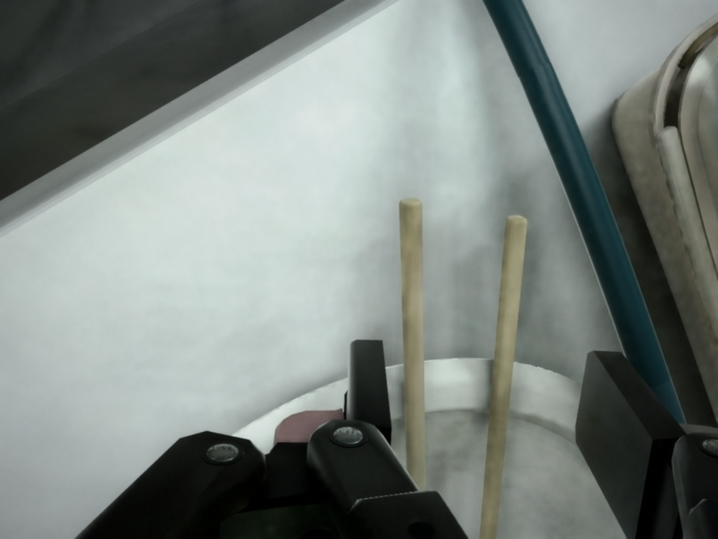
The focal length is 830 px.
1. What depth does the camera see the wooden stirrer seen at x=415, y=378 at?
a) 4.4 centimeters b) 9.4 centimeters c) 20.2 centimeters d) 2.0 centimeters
c) 20.2 centimeters
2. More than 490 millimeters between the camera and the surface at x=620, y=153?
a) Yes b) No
b) No
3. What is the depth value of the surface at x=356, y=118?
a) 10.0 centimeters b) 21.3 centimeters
b) 21.3 centimeters
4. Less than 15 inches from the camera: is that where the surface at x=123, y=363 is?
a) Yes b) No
a) Yes
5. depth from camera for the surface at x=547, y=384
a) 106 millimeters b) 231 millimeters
b) 231 millimeters
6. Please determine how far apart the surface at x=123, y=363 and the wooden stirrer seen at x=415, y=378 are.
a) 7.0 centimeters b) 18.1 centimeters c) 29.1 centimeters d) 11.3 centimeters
a) 7.0 centimeters
